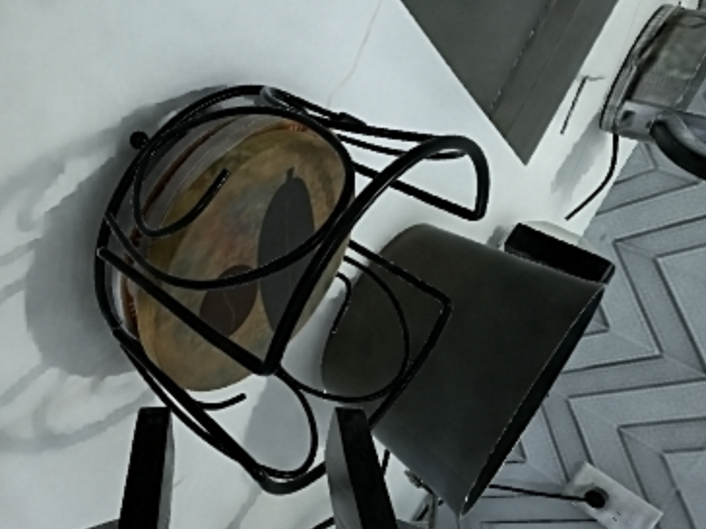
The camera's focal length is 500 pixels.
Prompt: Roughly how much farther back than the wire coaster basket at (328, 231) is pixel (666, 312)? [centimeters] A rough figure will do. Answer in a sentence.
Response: The distance from the camera to pixel (666, 312) exceeds that to the wire coaster basket at (328, 231) by 96 cm.

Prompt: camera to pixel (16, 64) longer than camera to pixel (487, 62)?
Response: no

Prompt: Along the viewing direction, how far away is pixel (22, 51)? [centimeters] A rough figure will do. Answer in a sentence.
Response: The distance from the camera to pixel (22, 51) is 10 cm.

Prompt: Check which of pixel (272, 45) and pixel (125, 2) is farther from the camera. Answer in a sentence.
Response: Seen from the camera, of pixel (272, 45) and pixel (125, 2) the further one is pixel (272, 45).

